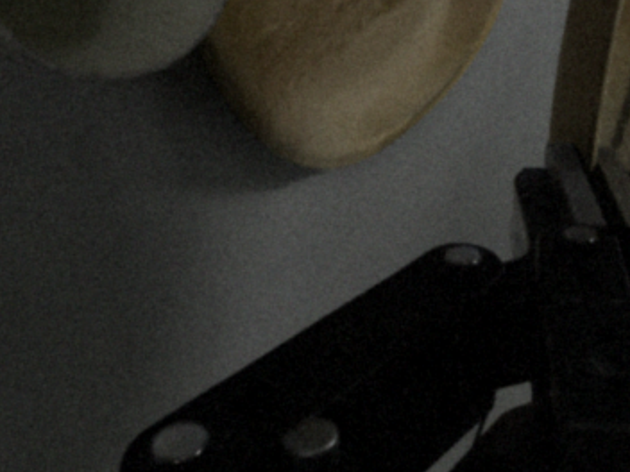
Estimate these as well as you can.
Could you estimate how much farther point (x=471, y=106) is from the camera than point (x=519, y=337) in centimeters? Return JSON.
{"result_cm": 43.1}
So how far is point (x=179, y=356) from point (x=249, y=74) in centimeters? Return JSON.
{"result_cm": 14.5}
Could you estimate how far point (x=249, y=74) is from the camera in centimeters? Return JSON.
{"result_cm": 36.4}
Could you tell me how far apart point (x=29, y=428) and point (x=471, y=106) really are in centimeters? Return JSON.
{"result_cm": 32.9}
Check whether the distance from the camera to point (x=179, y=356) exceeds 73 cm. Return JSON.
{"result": false}
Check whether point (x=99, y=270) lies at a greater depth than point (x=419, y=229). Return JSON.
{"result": false}
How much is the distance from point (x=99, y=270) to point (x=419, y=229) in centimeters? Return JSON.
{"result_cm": 23.5}
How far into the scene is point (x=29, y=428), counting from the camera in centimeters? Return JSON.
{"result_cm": 37.1}
